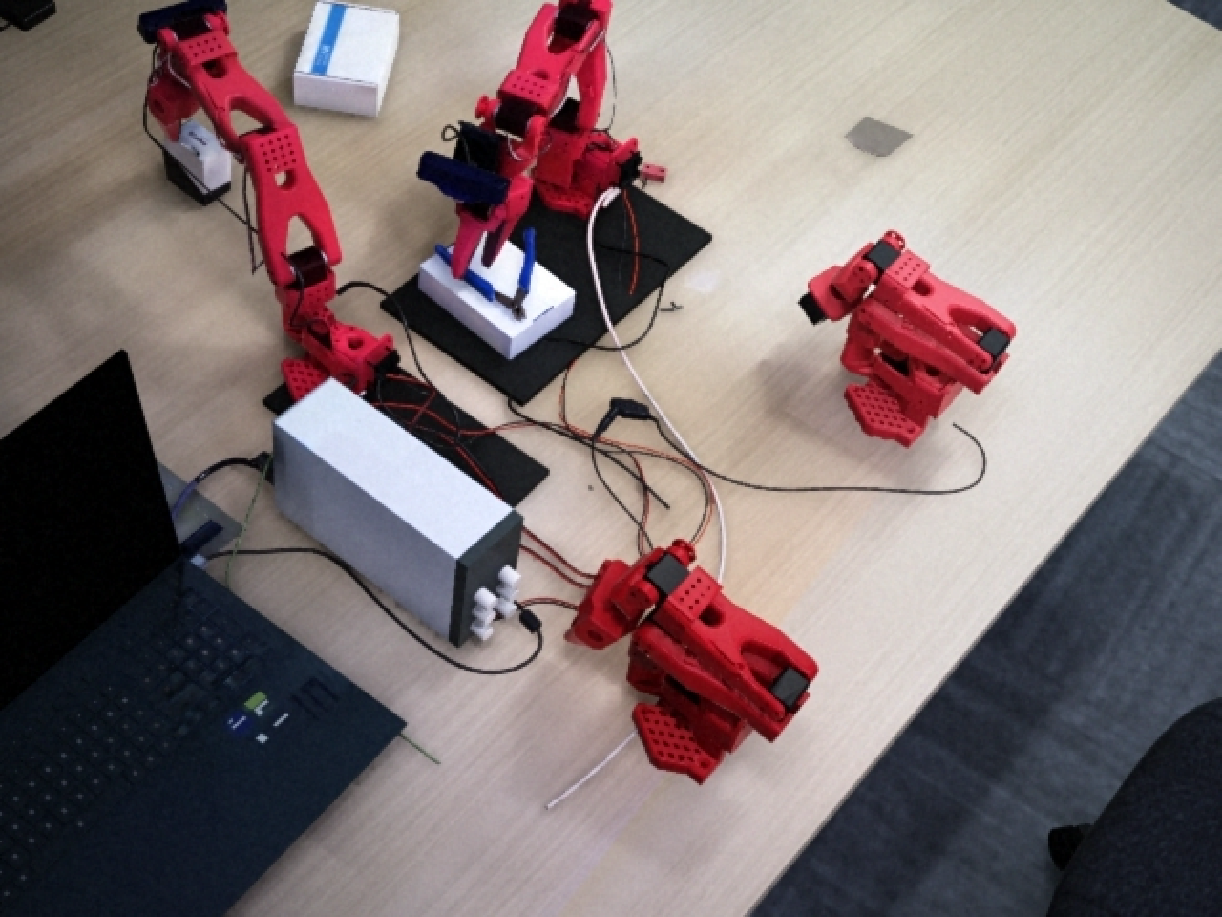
Operator: What does the power supply near (463, 572) measure lengthwise in meters? Leave out the unit.
Robot: 0.26
Operator: Find the depth of the blue striped box near (325, 67). Give it in meters. Leave out the unit.
Robot: 1.91
Operator: Which is closer: the flat grey slab near (879, 136), the white box near (440, 287)?
Robot: white box
